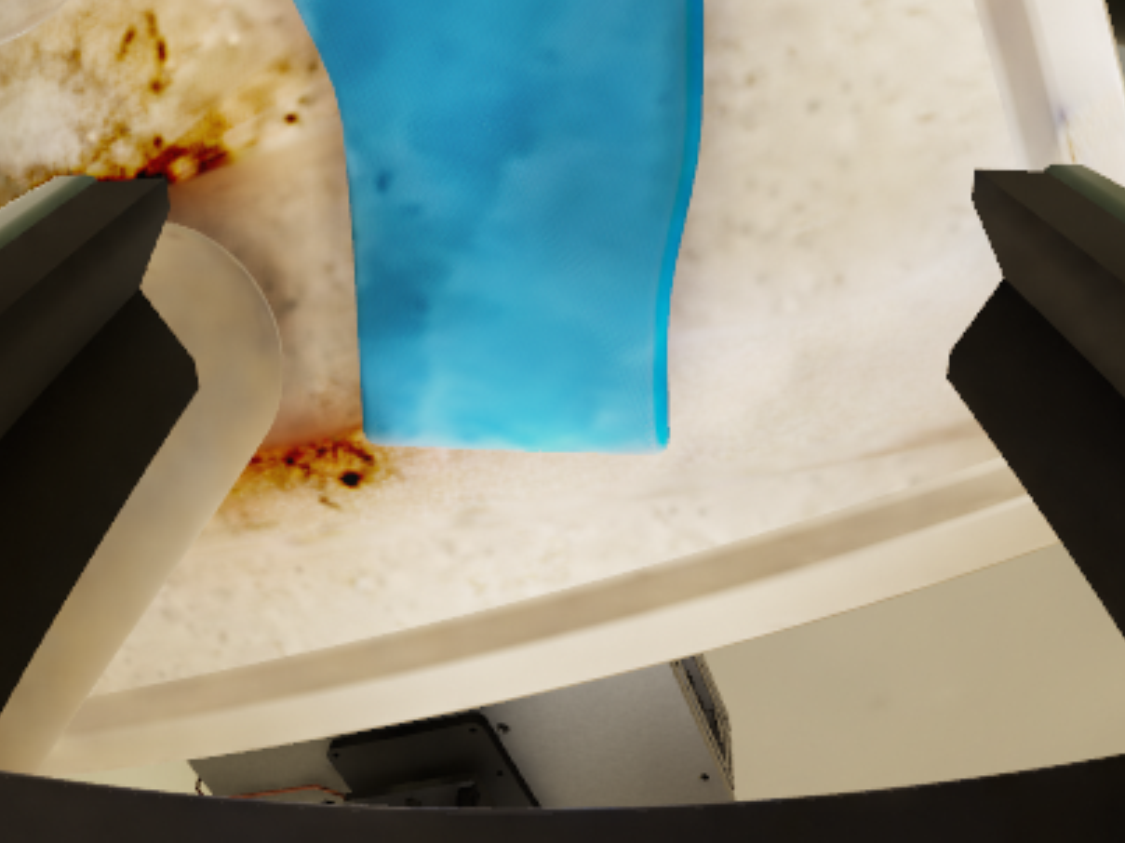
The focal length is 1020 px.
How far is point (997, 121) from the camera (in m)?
0.190
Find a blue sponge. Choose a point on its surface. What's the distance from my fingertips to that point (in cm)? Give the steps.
Where the fingertips would meet: pixel (570, 234), depth: about 10.2 cm
Blue sponge: pixel (526, 104), depth: about 16.8 cm
Forward = object depth - fingertip depth = 16.8 - 10.2 = 6.6 cm
Right of the fingertips: about -1.0 cm
Down from the fingertips: about -2.9 cm
Straight-line distance = sqrt(forward^2 + right^2 + down^2) = sqrt(6.6^2 + (-1.0)^2 + (-2.9)^2) = 7.3 cm
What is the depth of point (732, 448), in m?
0.220
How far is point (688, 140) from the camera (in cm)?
16.9
